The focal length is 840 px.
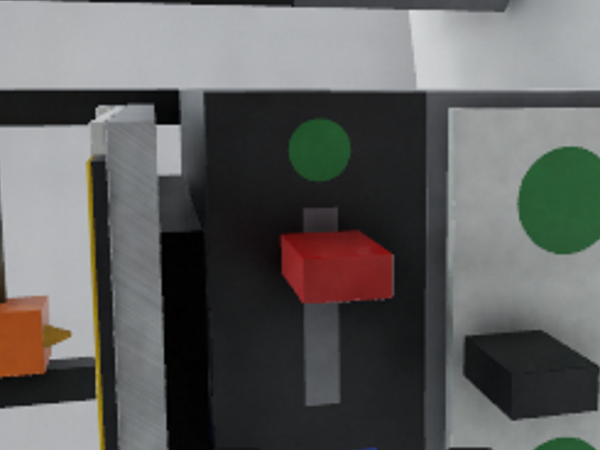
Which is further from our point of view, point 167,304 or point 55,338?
point 55,338

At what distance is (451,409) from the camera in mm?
198

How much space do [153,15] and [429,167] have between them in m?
0.382

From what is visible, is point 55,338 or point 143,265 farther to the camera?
point 55,338

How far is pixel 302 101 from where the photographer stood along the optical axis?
0.607 ft

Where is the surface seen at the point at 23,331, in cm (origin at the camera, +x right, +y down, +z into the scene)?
(-10.4, 4.0, 33.2)

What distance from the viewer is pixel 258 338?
0.192 metres

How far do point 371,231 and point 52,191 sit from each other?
0.350 metres

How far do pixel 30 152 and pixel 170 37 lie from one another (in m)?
0.109

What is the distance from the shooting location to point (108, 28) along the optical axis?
0.529m

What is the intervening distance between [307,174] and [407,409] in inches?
2.42

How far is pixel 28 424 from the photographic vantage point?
47.6 cm

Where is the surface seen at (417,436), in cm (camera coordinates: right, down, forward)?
(2.8, 5.1, 20.2)

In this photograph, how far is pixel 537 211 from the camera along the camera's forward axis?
0.637 feet

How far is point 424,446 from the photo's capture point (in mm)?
203

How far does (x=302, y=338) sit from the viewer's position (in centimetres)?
19.4

